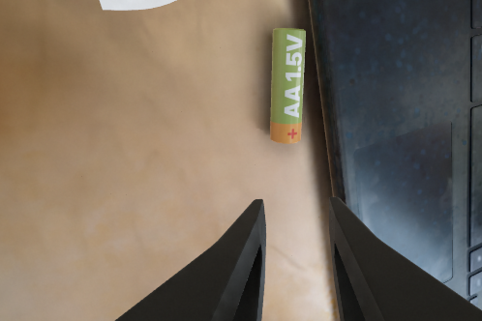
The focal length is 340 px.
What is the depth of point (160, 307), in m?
0.056
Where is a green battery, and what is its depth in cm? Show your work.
Pixel: (293, 68)
Opposite edges: (284, 143), (289, 28)
Apparent size = √((289 - 284)² + (143 - 28)²) = 115 px
True size ≈ 5.0 cm
Distance from the camera = focal length × true size / apparent size = 340 × 5.0 / 115 = 14.8 cm
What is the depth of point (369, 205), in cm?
17.8
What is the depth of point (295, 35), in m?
0.141
